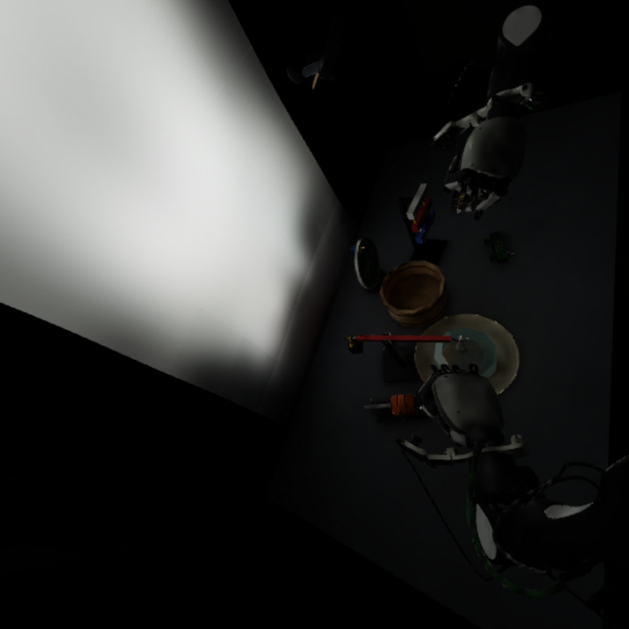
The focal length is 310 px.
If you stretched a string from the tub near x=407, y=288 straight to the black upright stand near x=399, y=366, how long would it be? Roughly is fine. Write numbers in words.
Twenty-one centimetres.

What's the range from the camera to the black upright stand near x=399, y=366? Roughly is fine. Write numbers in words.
Seventy-four centimetres.

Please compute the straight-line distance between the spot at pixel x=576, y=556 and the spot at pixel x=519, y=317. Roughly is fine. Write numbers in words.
Fifty-one centimetres.

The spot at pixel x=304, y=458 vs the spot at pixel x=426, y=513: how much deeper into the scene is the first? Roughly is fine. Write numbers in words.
Sixteen centimetres.

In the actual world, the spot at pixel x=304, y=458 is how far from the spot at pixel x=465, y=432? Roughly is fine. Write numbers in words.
Forty-three centimetres.

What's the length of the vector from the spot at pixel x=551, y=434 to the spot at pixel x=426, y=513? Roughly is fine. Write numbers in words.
Twenty-seven centimetres.

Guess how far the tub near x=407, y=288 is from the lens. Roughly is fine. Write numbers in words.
Eighty-one centimetres.

